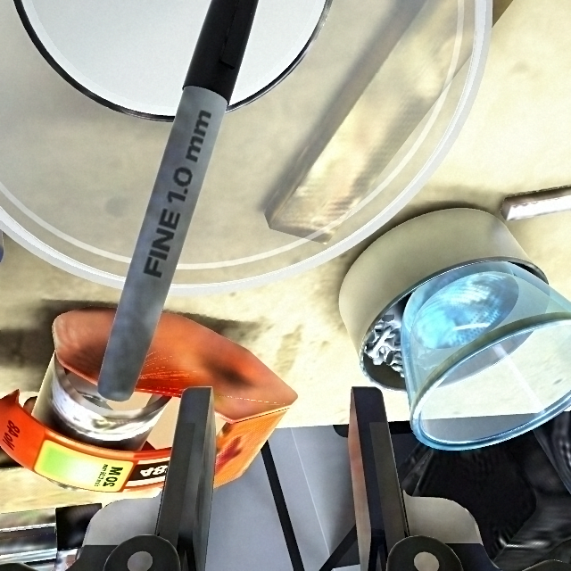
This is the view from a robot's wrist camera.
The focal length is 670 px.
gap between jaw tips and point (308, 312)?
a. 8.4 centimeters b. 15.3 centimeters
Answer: b. 15.3 centimeters
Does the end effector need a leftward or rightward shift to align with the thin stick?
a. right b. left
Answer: a. right
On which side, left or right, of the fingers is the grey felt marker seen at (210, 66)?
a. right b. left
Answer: b. left
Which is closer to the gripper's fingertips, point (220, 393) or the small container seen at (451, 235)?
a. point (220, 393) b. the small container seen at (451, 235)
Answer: a. point (220, 393)
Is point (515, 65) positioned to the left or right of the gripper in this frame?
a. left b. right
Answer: b. right
